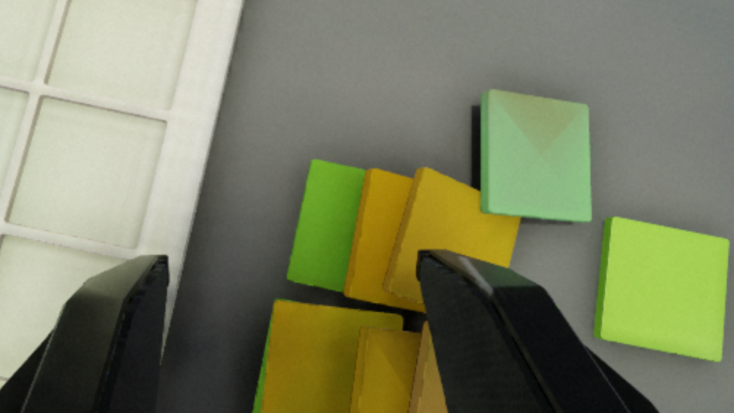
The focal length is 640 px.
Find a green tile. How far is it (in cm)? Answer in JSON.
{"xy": [555, 177], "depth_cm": 14.0}
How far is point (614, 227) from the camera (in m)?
0.141
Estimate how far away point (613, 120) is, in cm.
14.9
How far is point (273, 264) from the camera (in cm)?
13.9
